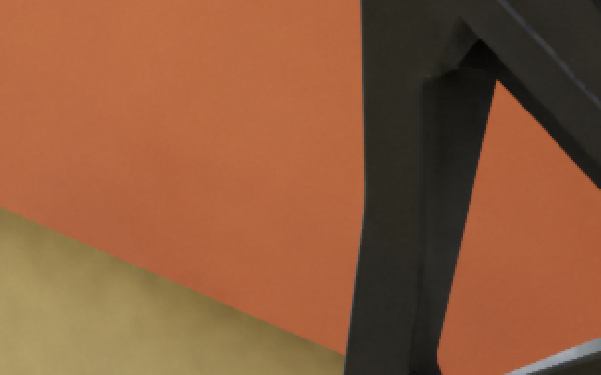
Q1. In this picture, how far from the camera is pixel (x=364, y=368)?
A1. around 0.370 m

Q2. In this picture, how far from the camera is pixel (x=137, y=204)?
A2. around 0.662 m

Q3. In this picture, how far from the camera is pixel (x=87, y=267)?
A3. around 0.747 m

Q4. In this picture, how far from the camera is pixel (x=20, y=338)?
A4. around 0.774 m

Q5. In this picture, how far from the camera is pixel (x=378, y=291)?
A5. around 0.362 m

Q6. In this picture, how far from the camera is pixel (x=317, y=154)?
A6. around 0.622 m

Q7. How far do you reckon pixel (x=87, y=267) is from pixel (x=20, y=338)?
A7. around 0.037 m

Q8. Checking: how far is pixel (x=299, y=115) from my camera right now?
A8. around 0.623 m

